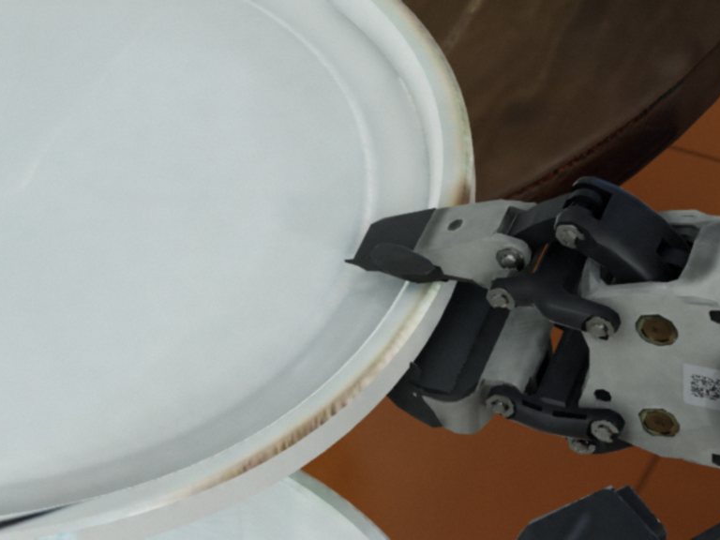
Of the point at (x=672, y=246) and the point at (x=527, y=74), is the latter farther from the camera?
Answer: Yes.
Camera distance of the point at (x=102, y=104)?
Answer: Maybe 120.4 centimetres.
How long would a straight line from the point at (x=230, y=197) to the point at (x=596, y=289) be?
Answer: About 13.9 centimetres apart.
Is the separation between the point at (x=254, y=408) and the camera under 300 centimetres?
Answer: Yes.
